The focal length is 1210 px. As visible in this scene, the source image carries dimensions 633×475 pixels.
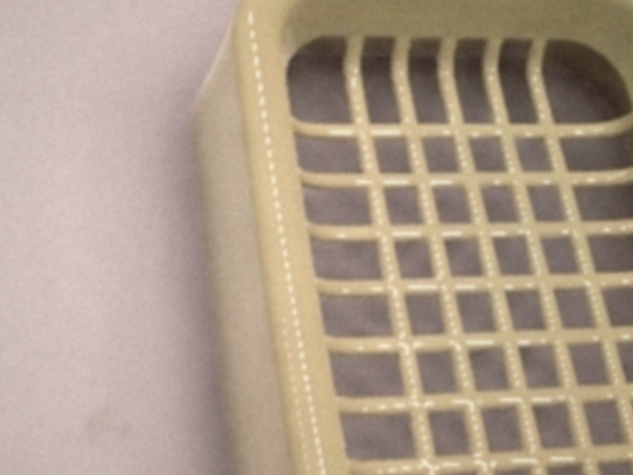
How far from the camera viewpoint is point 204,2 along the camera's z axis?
23.3 cm

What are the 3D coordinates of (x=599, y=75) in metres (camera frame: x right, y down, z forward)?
(0.056, -0.032, 0.244)

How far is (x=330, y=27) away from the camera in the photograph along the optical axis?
8.24 inches

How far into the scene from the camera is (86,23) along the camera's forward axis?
224 mm

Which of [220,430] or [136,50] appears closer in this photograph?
[220,430]

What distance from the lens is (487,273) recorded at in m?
0.20

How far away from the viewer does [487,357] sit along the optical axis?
0.21 meters

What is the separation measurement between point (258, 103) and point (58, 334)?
5.0 centimetres

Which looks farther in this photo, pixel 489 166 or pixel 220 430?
pixel 489 166

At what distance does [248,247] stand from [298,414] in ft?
0.10

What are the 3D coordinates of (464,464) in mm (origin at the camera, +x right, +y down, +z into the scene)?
(22, 34, 186)

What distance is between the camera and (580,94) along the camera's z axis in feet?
0.81

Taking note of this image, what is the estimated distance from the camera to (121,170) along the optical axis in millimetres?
212

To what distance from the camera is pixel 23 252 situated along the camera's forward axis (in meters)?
0.20

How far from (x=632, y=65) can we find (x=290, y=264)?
0.274ft

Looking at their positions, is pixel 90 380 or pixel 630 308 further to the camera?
pixel 630 308

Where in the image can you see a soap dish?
(254, 277)

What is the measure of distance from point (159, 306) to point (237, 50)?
45 millimetres
